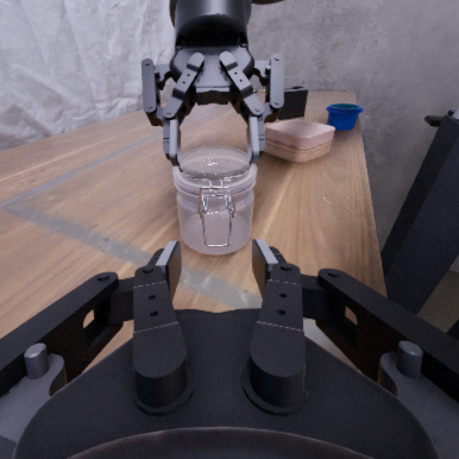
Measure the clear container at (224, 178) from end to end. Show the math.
Real size: about 10.9 cm
Endpoints: (215, 146), (215, 254)
Size in the image = 254 - 146 = 108 px
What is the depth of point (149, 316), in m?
0.071
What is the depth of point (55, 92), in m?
0.620
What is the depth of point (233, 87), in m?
0.224
